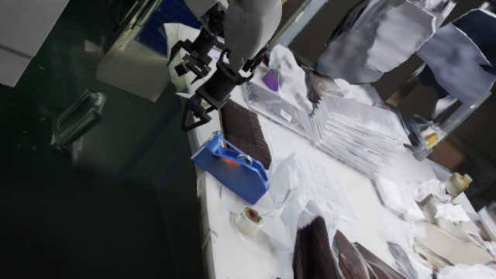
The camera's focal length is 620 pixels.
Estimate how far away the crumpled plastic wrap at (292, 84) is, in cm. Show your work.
Actual span ≈ 28.0 cm
Edge pixels: (276, 45), (303, 110)
Apparent span = √((303 − 276)² + (110 − 45)²) = 70 px
Distance = focal length × actual span / apparent span = 620 × 28.0 / 70 = 248.0 cm
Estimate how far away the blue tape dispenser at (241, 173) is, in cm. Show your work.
Actual span ≈ 22.1 cm
Edge pixels: (203, 143), (265, 192)
Apparent span = √((265 − 203)² + (192 − 143)²) = 79 px
Distance = focal length × actual span / apparent span = 620 × 22.1 / 79 = 173.4 cm
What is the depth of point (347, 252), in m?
1.77
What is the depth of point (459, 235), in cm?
241.0
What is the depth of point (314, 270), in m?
1.58
